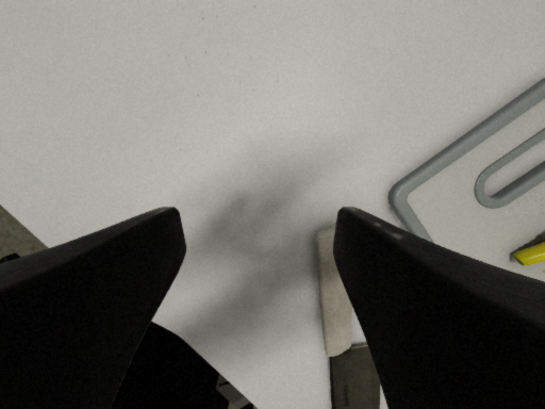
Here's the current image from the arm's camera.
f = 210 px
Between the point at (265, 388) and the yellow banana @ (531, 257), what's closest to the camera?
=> yellow banana @ (531, 257)
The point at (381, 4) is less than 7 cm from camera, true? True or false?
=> False.
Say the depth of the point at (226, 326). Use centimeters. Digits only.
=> 20.8
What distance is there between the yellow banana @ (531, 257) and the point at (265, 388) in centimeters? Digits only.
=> 27.2
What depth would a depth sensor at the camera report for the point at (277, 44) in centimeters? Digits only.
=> 16.0
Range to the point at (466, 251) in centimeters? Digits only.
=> 18.1
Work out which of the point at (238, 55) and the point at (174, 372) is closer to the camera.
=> point at (238, 55)
